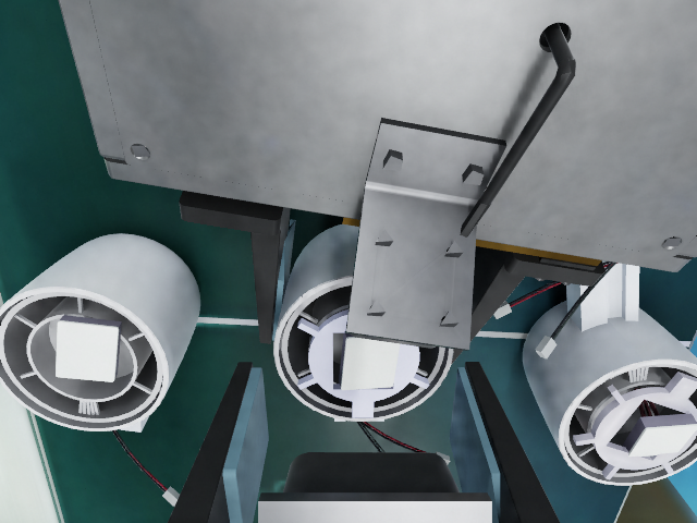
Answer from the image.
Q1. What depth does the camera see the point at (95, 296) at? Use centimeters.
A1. 16.0cm

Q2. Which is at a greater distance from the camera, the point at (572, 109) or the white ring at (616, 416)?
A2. the white ring at (616, 416)

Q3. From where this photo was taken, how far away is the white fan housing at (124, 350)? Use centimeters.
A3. 18.8cm

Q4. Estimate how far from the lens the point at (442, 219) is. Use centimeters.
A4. 11.5cm

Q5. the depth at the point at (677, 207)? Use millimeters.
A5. 116mm

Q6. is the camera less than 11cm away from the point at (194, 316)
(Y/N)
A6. N

